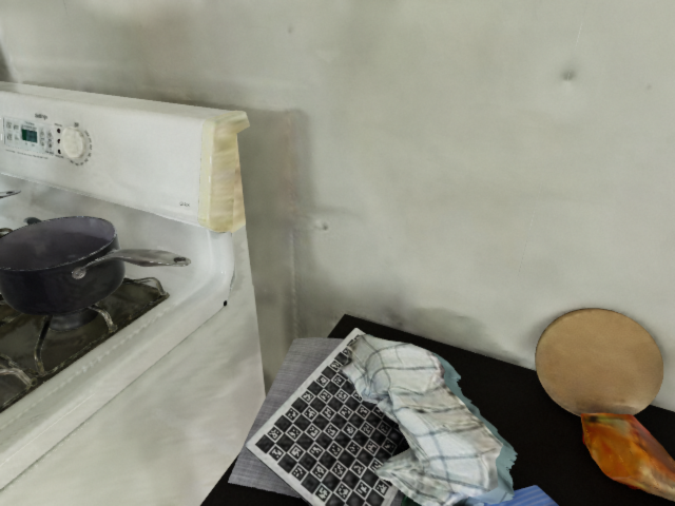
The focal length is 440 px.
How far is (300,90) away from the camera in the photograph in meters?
0.78

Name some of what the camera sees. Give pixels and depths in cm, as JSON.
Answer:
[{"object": "round brown disc", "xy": [619, 365], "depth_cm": 70.3}, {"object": "dark saucepan", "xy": [33, 285], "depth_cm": 58.2}, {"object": "oven knob", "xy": [72, 148], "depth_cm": 74.0}, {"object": "crumpled towel", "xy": [406, 390], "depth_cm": 65.1}, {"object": "grate", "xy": [40, 372], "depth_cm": 56.5}]

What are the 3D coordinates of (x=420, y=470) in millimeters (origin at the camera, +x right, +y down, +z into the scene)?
(113, 298, 605)

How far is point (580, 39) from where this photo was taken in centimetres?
57.8

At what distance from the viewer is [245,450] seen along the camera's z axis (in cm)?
66.2

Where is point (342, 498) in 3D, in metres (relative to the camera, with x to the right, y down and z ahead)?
(0.006, 0.322, 0.581)

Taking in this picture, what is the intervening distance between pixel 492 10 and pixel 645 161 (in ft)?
0.97

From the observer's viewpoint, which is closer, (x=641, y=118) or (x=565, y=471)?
(x=641, y=118)

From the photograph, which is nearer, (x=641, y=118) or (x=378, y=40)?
(x=641, y=118)

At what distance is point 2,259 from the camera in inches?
25.38

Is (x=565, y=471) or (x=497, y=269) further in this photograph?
(x=497, y=269)

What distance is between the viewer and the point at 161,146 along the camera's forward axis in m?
0.68

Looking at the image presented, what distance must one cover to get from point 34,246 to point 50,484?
36.1 centimetres

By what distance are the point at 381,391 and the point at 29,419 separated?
44.8 cm

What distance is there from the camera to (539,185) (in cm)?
68.0

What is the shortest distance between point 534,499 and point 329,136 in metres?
0.63

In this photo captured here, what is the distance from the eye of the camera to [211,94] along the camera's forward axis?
2.843 ft

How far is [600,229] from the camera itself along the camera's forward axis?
670 millimetres
